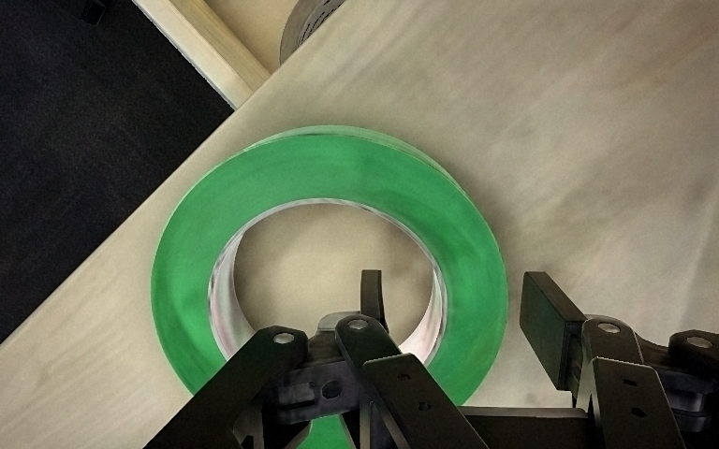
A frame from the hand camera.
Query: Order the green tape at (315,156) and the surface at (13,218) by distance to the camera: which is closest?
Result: the green tape at (315,156)
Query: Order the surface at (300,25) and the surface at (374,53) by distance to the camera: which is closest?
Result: the surface at (374,53)
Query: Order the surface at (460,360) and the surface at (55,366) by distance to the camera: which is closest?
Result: the surface at (460,360)
